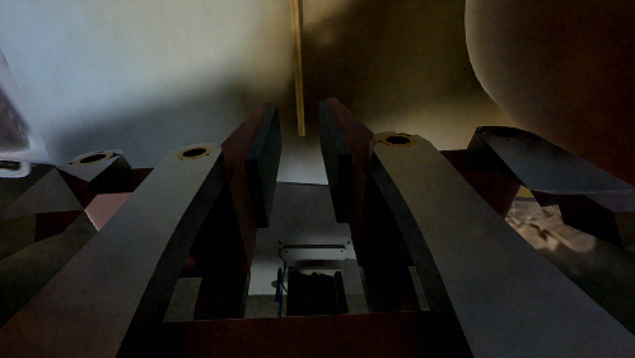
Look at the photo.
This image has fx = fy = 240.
From where the picture was taken, the short skewer located at (294, 14) is about 10.9 cm away.
From where the picture was taken, the spot at pixel (444, 130) is about 14.5 cm away.
From where the picture was taken, the spot at pixel (615, 277) is about 87.1 cm away.
From where the picture was taken, the spot at pixel (359, 47) is about 12.2 cm away.
